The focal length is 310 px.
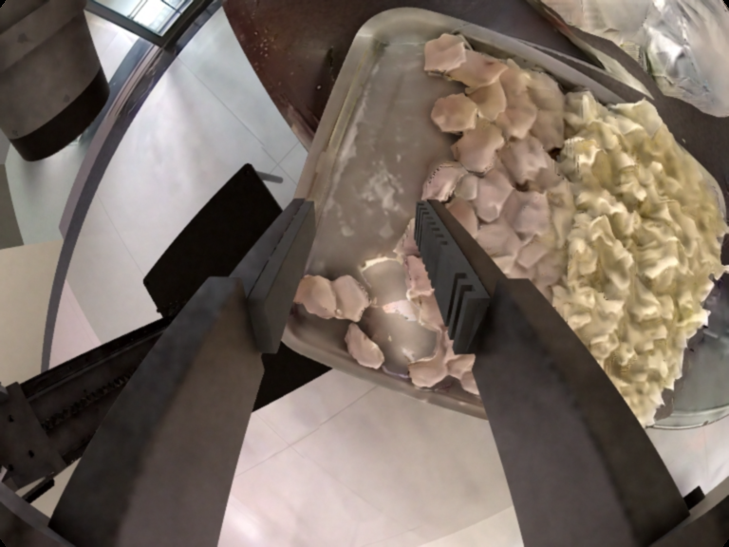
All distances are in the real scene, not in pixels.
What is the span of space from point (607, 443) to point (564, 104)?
23.1 cm

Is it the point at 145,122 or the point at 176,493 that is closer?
the point at 176,493

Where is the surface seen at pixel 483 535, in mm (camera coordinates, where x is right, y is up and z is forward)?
(618, -1358, 1125)

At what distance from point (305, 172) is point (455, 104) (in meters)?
0.11

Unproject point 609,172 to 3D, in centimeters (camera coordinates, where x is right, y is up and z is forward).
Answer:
(16.3, 6.7, 15.4)

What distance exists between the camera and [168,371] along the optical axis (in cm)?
2.6

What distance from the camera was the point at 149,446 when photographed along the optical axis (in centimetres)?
1.9

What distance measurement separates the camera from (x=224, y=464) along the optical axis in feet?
0.10

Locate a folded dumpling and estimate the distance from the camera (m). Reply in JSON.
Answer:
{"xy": [309, 293], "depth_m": 0.208}

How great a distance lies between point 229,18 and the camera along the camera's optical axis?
0.20 metres

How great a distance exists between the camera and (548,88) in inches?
6.14

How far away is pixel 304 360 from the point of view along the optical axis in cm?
70.3

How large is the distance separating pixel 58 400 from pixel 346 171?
576 mm

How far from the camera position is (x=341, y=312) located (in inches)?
7.90

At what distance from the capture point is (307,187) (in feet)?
0.65

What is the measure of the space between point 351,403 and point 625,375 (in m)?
1.02

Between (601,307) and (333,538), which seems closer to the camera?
(601,307)
